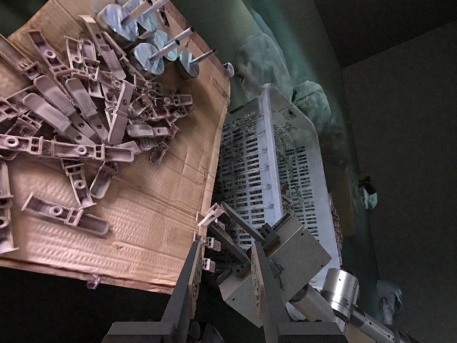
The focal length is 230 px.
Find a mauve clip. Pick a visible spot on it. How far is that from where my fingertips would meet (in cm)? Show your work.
Where the fingertips would meet: at (226, 257), depth ≈ 17.8 cm
Mauve clip: at (127, 94), depth ≈ 35.3 cm
Forward = object depth − fingertip depth = 35.3 − 17.8 = 17.5 cm
Right of the fingertips ≈ -15.4 cm
Down from the fingertips ≈ -18.4 cm
Straight-line distance = √(forward² + right² + down²) = √(17.5² + (-15.4)² + (-18.4)²) = 29.7 cm
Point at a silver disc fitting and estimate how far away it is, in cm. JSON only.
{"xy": [153, 62], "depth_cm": 42.5}
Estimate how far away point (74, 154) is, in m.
0.294
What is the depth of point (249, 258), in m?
0.323
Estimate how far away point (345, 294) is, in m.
0.407
